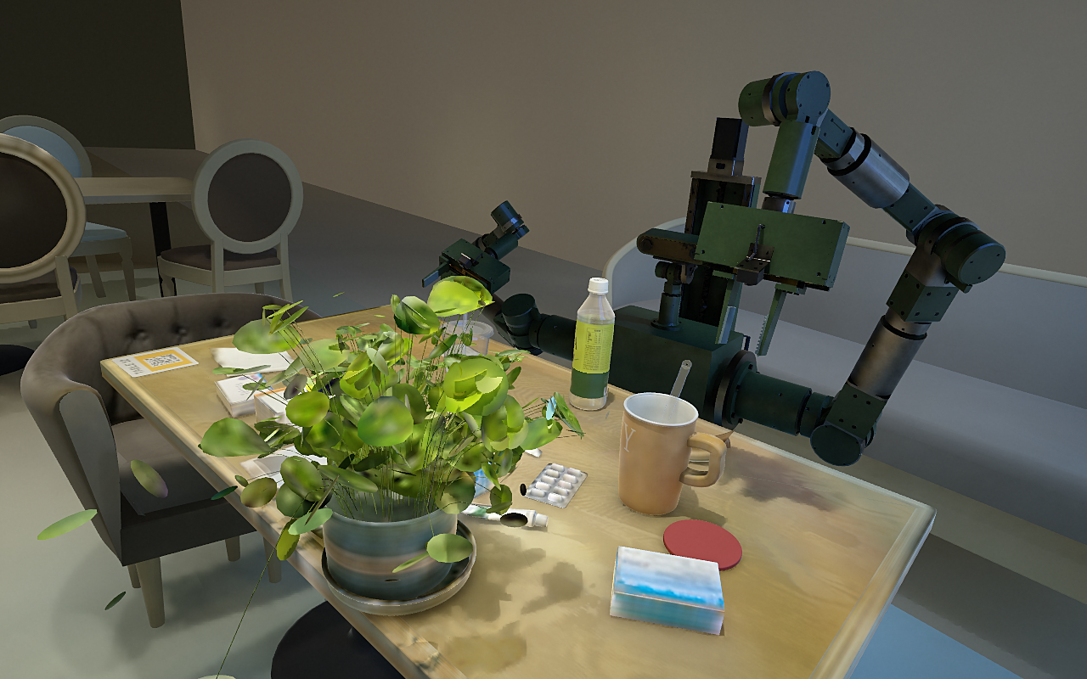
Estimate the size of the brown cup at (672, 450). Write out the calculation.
True size ≈ 13.4 cm
Edges: (669, 512), (676, 403)
Size in pixels = √((676 - 669)² + (512 - 403)²) = 109 px
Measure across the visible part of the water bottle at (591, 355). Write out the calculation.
True size ≈ 19.1 cm
Edges: (586, 409), (598, 294)
Size in pixels = √((598 - 586)² + (409 - 294)²) = 116 px
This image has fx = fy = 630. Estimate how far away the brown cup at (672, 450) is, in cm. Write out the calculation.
Distance from the camera = focal length × true size / size in pixels = 630 × 13.4 / 109 = 77.4 cm
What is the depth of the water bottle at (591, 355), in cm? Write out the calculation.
Distance from the camera = focal length × true size / size in pixels = 630 × 19.1 / 116 = 103.7 cm
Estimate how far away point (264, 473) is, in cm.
79.3
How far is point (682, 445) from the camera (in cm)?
73.6
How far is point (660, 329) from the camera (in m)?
1.277
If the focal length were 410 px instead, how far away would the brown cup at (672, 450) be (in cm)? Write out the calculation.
Distance from the camera = focal length × true size / size in pixels = 410 × 13.4 / 109 = 50.4 cm
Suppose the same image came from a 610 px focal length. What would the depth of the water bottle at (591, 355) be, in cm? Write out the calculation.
Distance from the camera = focal length × true size / size in pixels = 610 × 19.1 / 116 = 100.4 cm
